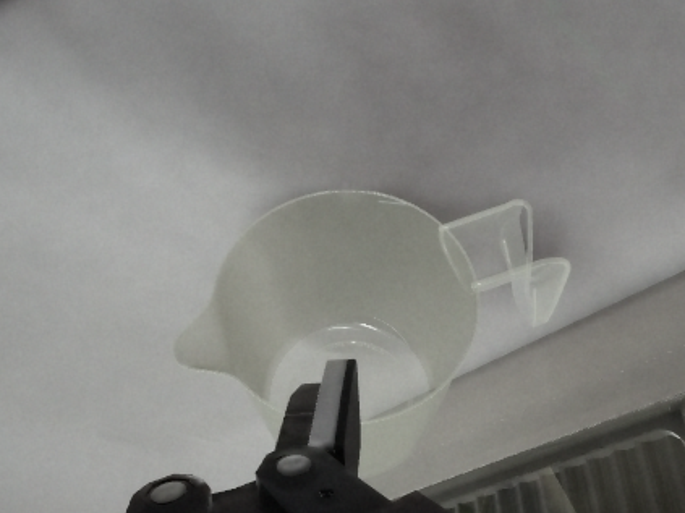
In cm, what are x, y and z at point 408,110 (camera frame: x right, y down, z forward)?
(2.0, -4.4, 20.3)

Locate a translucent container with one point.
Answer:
(404, 301)

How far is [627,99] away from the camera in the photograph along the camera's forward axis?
196mm

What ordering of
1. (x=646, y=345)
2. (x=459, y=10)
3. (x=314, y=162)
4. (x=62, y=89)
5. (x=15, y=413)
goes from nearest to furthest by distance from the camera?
(x=459, y=10) < (x=62, y=89) < (x=314, y=162) < (x=646, y=345) < (x=15, y=413)

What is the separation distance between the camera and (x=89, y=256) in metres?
0.27

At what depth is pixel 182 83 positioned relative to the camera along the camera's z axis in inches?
7.80

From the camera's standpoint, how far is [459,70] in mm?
190

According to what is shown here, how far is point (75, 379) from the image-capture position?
0.35 m

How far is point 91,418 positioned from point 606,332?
0.885 ft

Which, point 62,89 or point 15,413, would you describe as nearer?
point 62,89

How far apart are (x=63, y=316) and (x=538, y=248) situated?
199mm

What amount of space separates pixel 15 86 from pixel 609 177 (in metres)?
0.18

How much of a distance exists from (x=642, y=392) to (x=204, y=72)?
0.19 metres

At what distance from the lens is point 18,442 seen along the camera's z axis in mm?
411

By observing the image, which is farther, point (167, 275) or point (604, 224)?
point (167, 275)

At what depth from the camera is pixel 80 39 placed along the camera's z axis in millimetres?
188

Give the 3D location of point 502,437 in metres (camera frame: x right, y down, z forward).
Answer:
(0.070, 0.079, 0.300)

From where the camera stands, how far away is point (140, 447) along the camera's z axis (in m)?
0.41
